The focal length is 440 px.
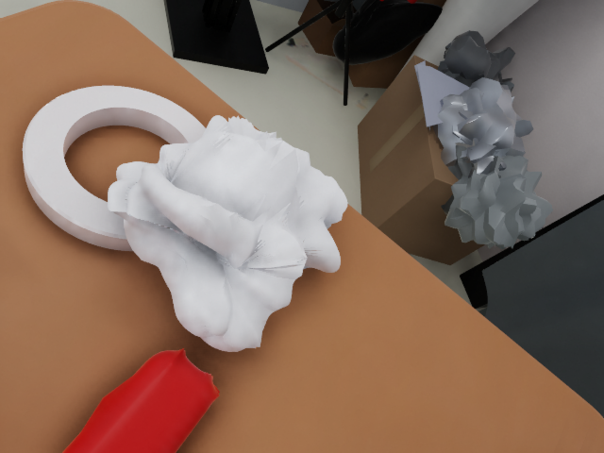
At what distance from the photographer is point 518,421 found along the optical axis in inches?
8.69

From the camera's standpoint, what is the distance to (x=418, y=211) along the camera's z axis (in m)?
1.125

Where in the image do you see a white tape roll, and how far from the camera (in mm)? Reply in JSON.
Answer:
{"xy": [164, 113], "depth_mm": 202}

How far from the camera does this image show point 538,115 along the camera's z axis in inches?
50.07

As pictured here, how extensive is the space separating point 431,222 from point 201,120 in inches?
40.08

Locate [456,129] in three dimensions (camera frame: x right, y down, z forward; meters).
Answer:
(0.367, -0.230, 1.038)

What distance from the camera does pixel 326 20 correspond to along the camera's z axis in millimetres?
1532

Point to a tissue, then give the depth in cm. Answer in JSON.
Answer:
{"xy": [239, 185], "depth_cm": 15.1}

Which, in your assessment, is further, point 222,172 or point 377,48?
point 377,48

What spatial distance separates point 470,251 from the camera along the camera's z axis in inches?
50.52

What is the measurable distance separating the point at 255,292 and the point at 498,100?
1093mm

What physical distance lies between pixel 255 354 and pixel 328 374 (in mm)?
34

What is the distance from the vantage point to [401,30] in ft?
4.391

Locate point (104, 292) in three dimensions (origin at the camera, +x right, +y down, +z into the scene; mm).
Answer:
(-74, 25, 164)

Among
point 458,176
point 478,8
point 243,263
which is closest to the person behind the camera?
point 243,263

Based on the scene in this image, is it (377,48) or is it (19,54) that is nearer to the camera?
(19,54)

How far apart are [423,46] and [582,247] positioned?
89.7 cm

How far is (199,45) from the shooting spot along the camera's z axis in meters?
1.309

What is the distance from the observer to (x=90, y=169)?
0.186 m
